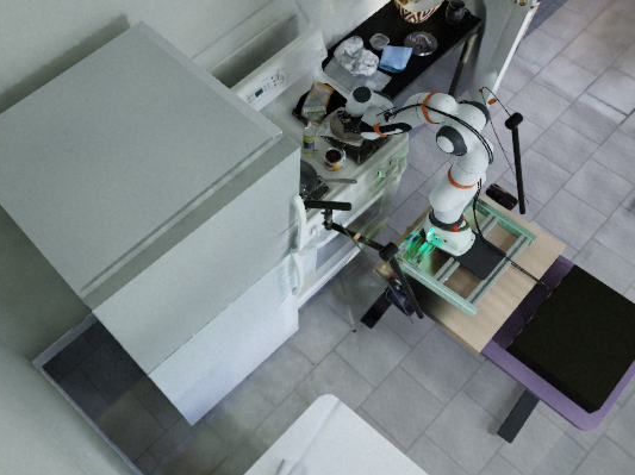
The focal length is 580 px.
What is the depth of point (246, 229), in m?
1.845
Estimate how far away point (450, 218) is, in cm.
240.5
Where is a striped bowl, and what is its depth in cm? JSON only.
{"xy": [405, 14], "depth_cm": 310.7}
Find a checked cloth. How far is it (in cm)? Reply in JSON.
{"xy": [325, 130], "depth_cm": 265.4}
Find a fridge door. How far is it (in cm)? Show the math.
Location: (193, 362)
Edges: (169, 400), (301, 287)
Apparent span = √((301 - 169)² + (400 - 287)²) = 174 px
Actual span ≈ 74.8 cm
Depth = focal length × actual span / apparent span = 580 × 74.8 / 174 = 249.3 cm
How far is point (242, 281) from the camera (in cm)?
214.3
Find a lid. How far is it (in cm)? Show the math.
Location: (429, 42)
Edges: (403, 44), (436, 44)
Apparent span = 436 - 403 = 33 px
Actual span ≈ 17.4 cm
Depth = focal length × actual span / apparent span = 580 × 17.4 / 33 = 305.8 cm
